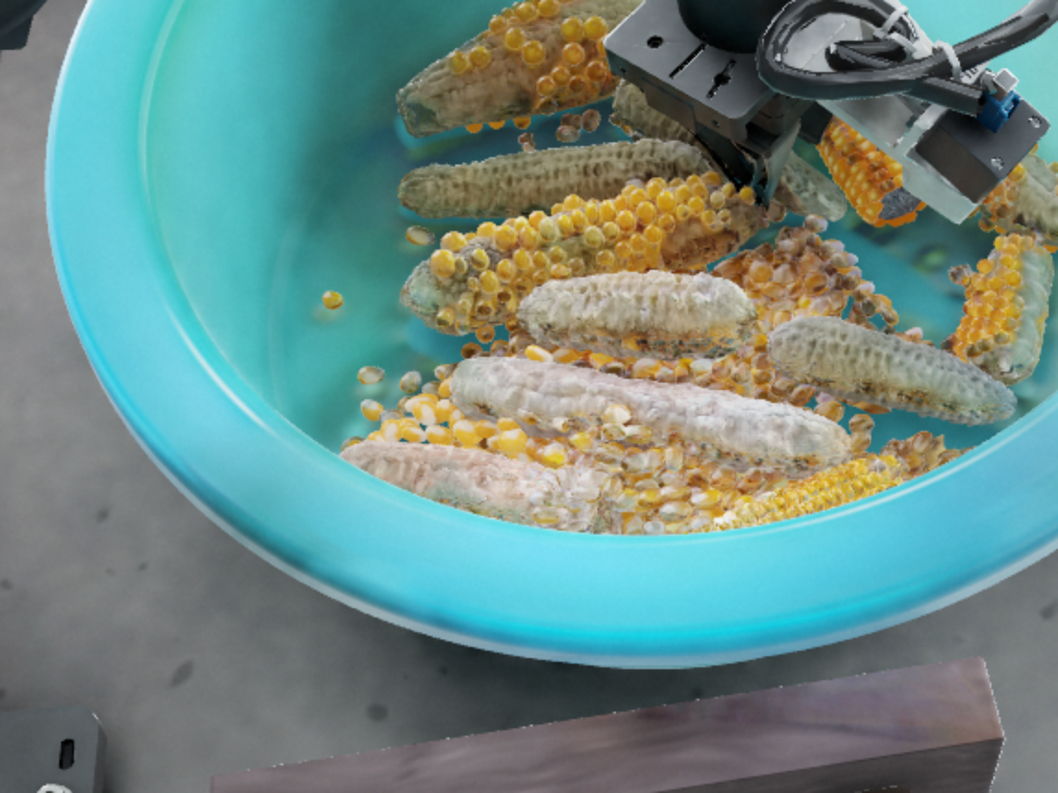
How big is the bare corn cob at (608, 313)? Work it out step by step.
Physical span ≈ 9.0 cm
Edges: (518, 310), (758, 320)
Span in the image = sqrt((758 - 518)^2 + (320 - 310)^2) = 240 px
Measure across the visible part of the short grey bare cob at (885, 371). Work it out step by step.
Physical span ≈ 9.2 cm
Edges: (767, 336), (1013, 411)
Span in the image = sqrt((1013 - 767)^2 + (411 - 336)^2) = 257 px
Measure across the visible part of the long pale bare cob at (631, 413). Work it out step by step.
Physical span ≈ 15.0 cm
Edges: (451, 381), (850, 452)
Span in the image = sqrt((850 - 451)^2 + (452 - 381)^2) = 405 px
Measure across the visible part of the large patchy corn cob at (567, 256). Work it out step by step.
Physical span ≈ 13.9 cm
Edges: (408, 306), (756, 197)
Span in the image = sqrt((756 - 408)^2 + (306 - 197)^2) = 365 px
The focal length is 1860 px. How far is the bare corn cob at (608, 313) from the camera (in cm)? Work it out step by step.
Depth = focal length * physical span / span in the image = 1860 * 9.0 / 240 = 69.8 cm
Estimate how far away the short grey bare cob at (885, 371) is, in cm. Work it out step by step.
Depth = focal length * physical span / span in the image = 1860 * 9.2 / 257 = 66.6 cm
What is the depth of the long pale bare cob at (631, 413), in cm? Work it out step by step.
Depth = focal length * physical span / span in the image = 1860 * 15.0 / 405 = 68.9 cm
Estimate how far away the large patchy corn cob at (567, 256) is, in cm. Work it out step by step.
Depth = focal length * physical span / span in the image = 1860 * 13.9 / 365 = 70.8 cm
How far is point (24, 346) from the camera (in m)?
0.745
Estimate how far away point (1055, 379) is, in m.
0.695
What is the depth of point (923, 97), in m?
0.603
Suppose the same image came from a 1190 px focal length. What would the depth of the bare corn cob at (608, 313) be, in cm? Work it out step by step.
Depth = focal length * physical span / span in the image = 1190 * 9.0 / 240 = 44.6 cm
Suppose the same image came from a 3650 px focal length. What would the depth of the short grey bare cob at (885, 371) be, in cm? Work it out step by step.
Depth = focal length * physical span / span in the image = 3650 * 9.2 / 257 = 130.7 cm
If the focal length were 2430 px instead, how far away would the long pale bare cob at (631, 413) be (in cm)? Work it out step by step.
Depth = focal length * physical span / span in the image = 2430 * 15.0 / 405 = 90.0 cm
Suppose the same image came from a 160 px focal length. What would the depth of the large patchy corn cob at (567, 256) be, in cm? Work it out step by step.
Depth = focal length * physical span / span in the image = 160 * 13.9 / 365 = 6.1 cm
